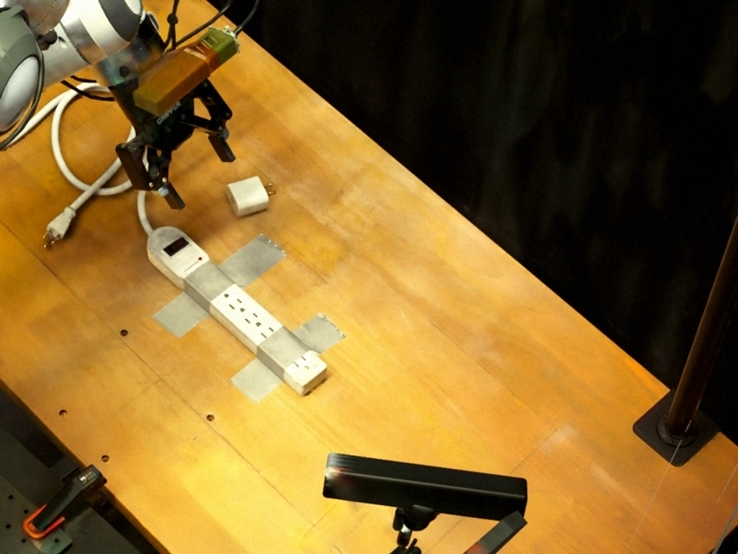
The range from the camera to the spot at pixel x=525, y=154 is 2.1m.
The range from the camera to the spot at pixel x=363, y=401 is 2.1m.
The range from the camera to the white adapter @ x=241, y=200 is 2.2m.
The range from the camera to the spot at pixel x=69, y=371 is 2.1m.
